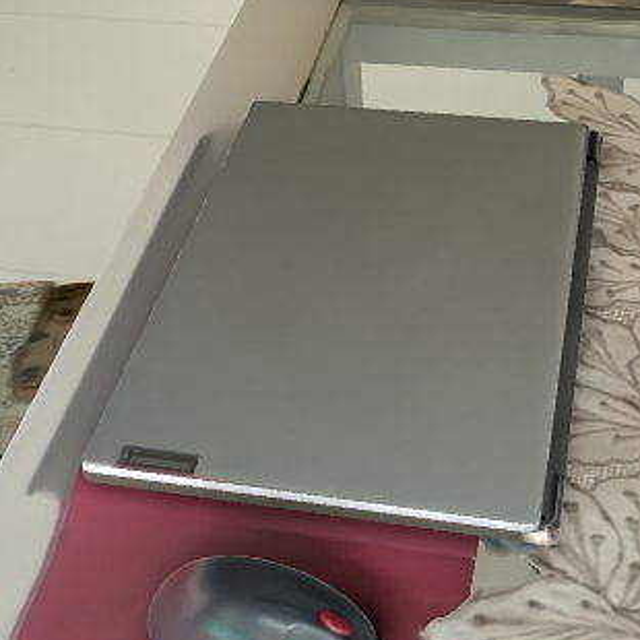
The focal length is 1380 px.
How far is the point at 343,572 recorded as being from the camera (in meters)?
0.709

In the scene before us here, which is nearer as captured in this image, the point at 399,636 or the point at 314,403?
the point at 399,636

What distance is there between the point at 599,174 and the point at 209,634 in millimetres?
463

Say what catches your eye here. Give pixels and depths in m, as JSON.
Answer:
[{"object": "grey laptop", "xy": [401, 329], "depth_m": 0.821}]

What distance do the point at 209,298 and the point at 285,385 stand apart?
9.3 cm

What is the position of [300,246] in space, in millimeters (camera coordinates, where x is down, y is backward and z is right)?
(-47, -886, -13)

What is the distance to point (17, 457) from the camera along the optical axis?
78.5 cm

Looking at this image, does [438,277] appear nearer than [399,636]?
No

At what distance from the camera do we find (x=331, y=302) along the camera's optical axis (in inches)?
33.17

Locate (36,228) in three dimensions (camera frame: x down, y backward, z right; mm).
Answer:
(-154, -2305, -476)

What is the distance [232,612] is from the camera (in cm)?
64.8

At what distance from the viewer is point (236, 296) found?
2.795ft

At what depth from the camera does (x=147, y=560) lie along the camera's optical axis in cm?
72.1

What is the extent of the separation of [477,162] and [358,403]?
0.245m

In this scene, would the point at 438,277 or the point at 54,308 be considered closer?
the point at 438,277

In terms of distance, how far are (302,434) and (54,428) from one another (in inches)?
5.86

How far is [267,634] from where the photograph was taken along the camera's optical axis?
2.107ft

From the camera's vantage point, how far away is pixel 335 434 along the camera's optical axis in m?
0.759
